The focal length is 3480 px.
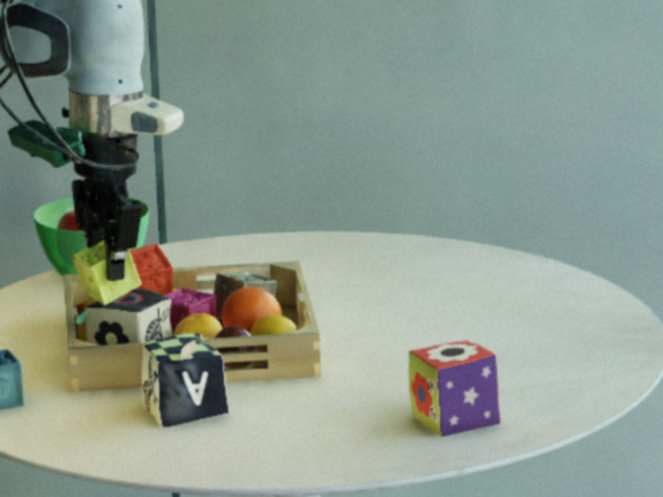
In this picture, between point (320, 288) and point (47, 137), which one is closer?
point (47, 137)

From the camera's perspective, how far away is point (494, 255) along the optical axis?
14.993ft

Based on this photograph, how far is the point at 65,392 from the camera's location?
413.5cm

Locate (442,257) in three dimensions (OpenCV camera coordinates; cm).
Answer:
(14.5, 1.1, 457.2)

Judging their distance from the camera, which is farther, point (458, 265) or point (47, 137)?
point (458, 265)

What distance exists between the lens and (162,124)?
405.2cm

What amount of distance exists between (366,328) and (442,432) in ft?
1.253

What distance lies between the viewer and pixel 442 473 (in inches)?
151.81

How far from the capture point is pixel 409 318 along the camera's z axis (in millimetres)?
4348

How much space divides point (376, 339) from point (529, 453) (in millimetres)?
422

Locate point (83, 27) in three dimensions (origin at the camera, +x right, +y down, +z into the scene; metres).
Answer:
(-0.288, -0.256, 4.040)

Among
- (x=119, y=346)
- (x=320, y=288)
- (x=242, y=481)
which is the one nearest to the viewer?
(x=242, y=481)

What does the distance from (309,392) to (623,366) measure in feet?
1.237

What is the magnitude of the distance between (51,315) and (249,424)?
479 mm

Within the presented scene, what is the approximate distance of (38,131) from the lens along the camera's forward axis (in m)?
4.073

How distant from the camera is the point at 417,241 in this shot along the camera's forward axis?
15.221ft

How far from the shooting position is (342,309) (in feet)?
14.388

